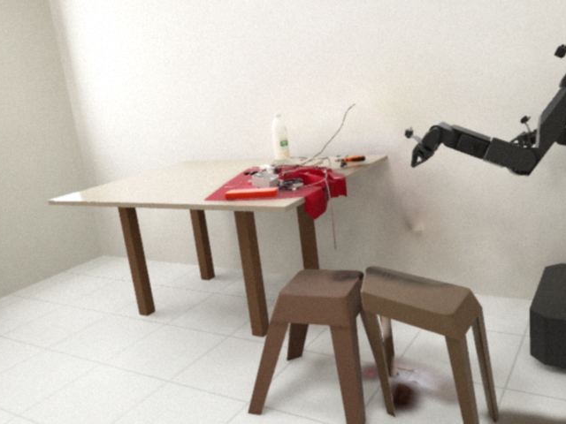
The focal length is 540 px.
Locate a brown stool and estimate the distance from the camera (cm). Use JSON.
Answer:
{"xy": [334, 306], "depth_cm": 203.2}

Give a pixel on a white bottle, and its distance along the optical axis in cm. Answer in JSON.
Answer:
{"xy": [279, 128], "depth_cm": 309.7}

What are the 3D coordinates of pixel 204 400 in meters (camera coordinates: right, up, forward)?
(-0.326, -0.787, 2.254)

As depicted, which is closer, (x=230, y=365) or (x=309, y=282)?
(x=309, y=282)

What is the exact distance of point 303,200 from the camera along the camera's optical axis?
219.6 centimetres

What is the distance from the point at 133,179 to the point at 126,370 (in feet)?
3.81

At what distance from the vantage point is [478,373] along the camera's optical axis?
2200 mm

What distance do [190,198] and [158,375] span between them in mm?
835

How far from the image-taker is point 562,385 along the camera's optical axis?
2.05 meters

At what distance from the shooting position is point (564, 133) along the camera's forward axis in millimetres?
2314

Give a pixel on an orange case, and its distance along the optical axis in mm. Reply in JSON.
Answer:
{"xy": [263, 193], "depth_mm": 2271}

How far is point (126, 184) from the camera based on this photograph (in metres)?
3.10

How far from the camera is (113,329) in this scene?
120.93 inches

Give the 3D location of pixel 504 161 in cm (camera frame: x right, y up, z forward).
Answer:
(78.9, 18.1, 192.3)

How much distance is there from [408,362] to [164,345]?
1.24 metres

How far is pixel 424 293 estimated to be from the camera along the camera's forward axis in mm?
1913

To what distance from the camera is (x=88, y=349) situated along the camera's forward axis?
2.86m

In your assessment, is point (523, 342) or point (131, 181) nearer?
point (523, 342)

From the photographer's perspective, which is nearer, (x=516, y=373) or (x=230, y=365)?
(x=516, y=373)

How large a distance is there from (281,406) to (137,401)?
63.9 cm
